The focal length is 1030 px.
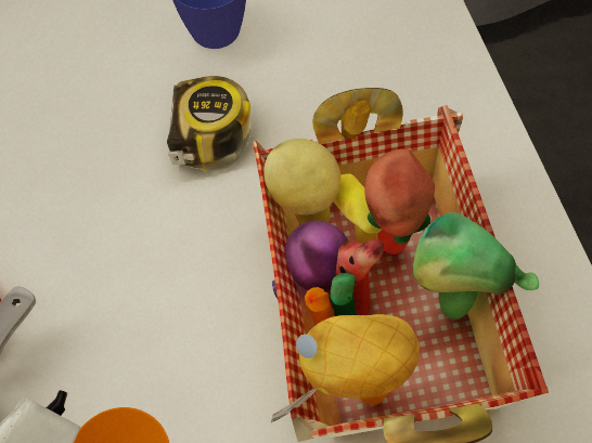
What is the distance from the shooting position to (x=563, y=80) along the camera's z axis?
193.7 cm

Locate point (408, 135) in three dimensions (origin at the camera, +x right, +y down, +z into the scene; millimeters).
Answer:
(97, -74, 885)

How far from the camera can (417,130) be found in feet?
2.893

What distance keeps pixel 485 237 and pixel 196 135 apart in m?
0.294

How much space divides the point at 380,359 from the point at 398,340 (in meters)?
0.019

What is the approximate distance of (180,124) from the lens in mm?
949

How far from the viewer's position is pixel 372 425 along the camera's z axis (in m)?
0.752

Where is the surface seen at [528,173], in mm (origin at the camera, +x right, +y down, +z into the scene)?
(219, -45, 963)

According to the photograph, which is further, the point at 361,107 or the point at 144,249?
the point at 144,249

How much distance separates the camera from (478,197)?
83.6cm

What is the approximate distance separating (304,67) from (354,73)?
1.99 inches

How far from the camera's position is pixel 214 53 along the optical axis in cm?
104.4

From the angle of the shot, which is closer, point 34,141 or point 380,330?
point 380,330

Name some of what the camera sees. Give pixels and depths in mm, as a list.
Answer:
- toy pineapple (372, 354): 729 mm
- brownish-yellow toy (352, 120): 844 mm
- pale yellow round toy (316, 183): 823 mm
- toy strawberry (404, 205): 799 mm

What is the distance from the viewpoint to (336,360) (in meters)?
0.736

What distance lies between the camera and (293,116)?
1.004m

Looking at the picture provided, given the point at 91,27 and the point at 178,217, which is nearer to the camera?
the point at 178,217

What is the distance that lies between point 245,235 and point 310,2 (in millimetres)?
279
